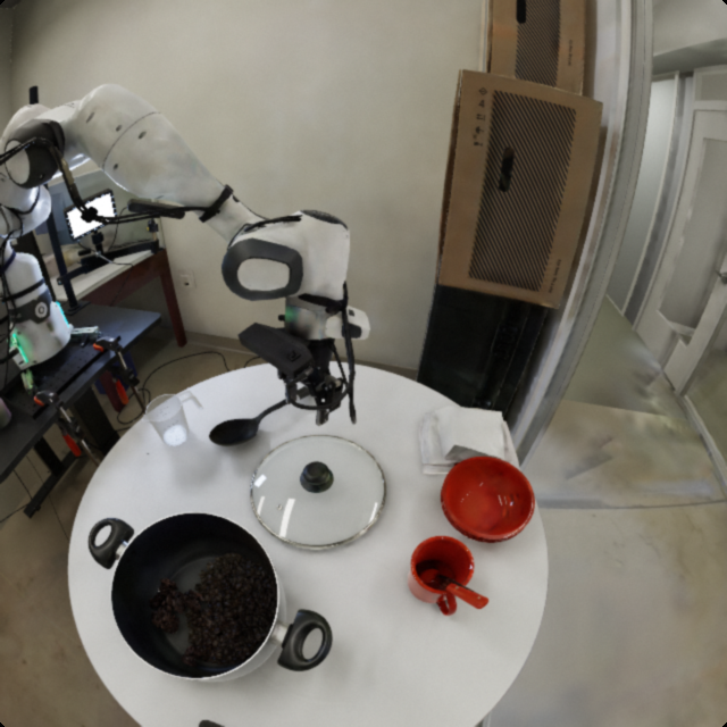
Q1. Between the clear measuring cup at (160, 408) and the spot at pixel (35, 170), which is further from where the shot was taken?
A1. the clear measuring cup at (160, 408)

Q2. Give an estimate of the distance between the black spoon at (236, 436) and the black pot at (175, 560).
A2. about 0.294 metres

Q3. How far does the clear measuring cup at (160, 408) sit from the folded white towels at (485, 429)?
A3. about 0.692 metres

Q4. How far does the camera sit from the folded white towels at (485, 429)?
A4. about 0.691 metres

